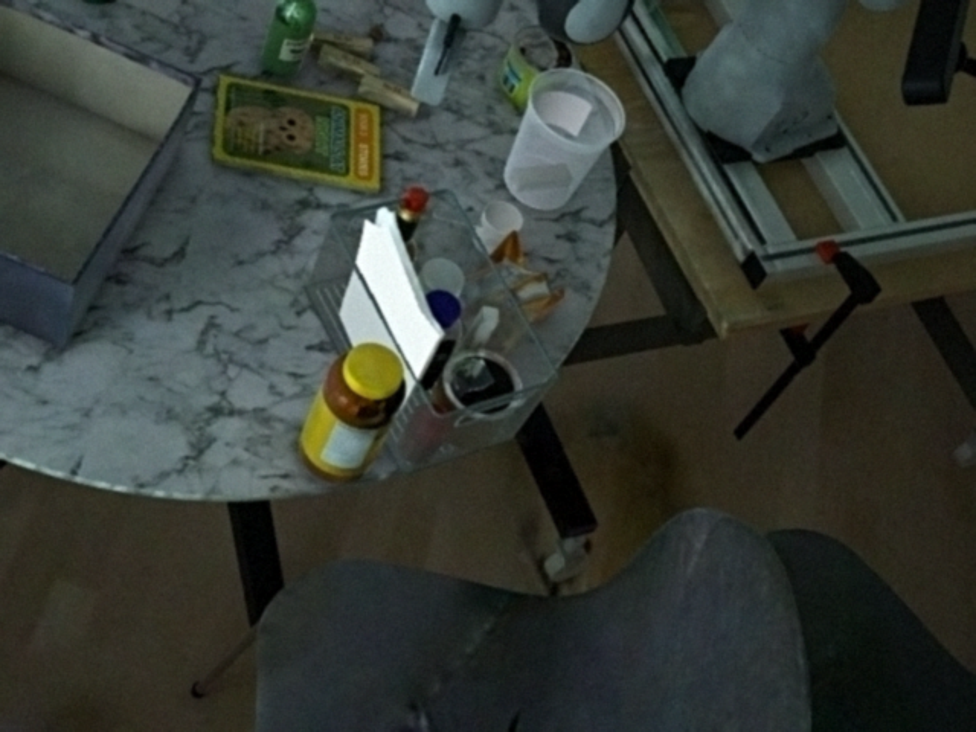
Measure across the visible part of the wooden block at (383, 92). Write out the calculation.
Real size: about 7.4 cm
Edge pixels: (360, 83), (418, 106)
Size in pixels = sqrt((418 - 360)^2 + (106 - 83)^2) = 62 px
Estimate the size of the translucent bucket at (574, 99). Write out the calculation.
Real size: about 16.4 cm
Edge pixels: (510, 190), (599, 80)
Size in pixels = sqrt((599 - 510)^2 + (190 - 80)^2) = 141 px
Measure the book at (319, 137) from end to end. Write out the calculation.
Real size: about 19.1 cm
Edge pixels: (215, 118), (379, 149)
Size in pixels = sqrt((379 - 215)^2 + (149 - 118)^2) = 167 px
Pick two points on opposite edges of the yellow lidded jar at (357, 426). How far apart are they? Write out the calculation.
Real size: about 7.6 cm
Edge pixels: (312, 405), (384, 439)
Size in pixels = sqrt((384 - 312)^2 + (439 - 405)^2) = 80 px
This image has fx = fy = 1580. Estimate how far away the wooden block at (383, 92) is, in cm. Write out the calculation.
Distance from the camera = focal length * real size / size in pixels = 1580 * 7.4 / 62 = 188.6 cm
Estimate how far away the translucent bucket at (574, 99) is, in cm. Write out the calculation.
Distance from the camera = focal length * real size / size in pixels = 1580 * 16.4 / 141 = 183.8 cm
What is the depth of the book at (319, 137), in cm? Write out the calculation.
Distance from the camera = focal length * real size / size in pixels = 1580 * 19.1 / 167 = 180.7 cm
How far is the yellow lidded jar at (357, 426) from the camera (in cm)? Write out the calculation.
Distance from the camera = focal length * real size / size in pixels = 1580 * 7.6 / 80 = 150.1 cm
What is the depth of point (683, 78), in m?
2.062
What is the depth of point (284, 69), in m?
1.842
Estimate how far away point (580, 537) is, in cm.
238.2
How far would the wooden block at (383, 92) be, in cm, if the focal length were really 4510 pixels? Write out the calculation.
Distance from the camera = focal length * real size / size in pixels = 4510 * 7.4 / 62 = 538.3 cm
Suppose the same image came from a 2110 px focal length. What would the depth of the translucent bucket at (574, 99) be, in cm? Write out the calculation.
Distance from the camera = focal length * real size / size in pixels = 2110 * 16.4 / 141 = 245.4 cm
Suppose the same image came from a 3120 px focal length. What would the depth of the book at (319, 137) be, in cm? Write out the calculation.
Distance from the camera = focal length * real size / size in pixels = 3120 * 19.1 / 167 = 356.8 cm
